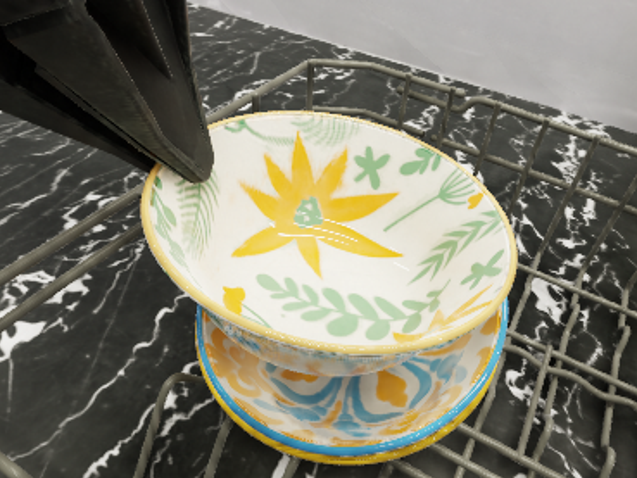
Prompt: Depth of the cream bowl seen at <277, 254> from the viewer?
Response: 21 cm.

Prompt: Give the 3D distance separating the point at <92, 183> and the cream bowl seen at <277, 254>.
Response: 22 cm.

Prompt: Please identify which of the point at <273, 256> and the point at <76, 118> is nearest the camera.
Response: The point at <76, 118>.

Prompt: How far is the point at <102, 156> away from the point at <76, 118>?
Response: 27 cm.

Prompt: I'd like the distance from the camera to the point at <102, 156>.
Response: 39 cm.

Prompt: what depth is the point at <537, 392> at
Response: 24 cm.

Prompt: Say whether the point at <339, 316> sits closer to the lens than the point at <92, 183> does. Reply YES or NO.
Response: YES.

